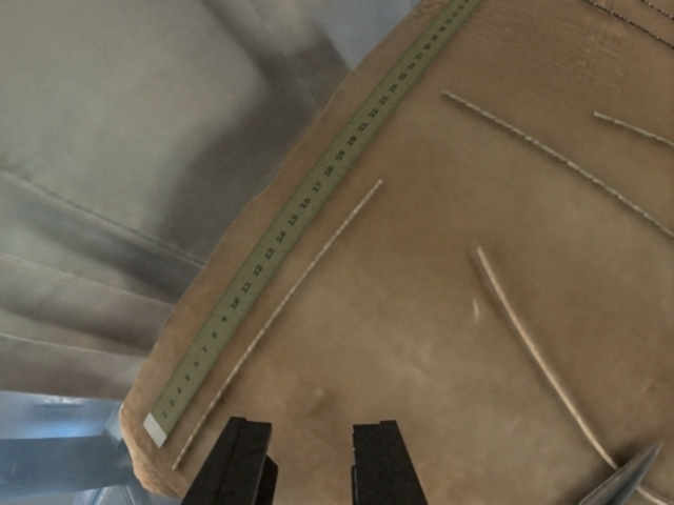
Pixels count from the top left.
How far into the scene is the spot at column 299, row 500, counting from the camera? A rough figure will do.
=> Maybe 0.12 metres.
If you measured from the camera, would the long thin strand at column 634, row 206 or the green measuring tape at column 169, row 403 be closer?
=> The long thin strand is closest.
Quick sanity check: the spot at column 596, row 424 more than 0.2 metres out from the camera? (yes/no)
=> No
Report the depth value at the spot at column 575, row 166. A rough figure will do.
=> The depth is 0.12 metres.
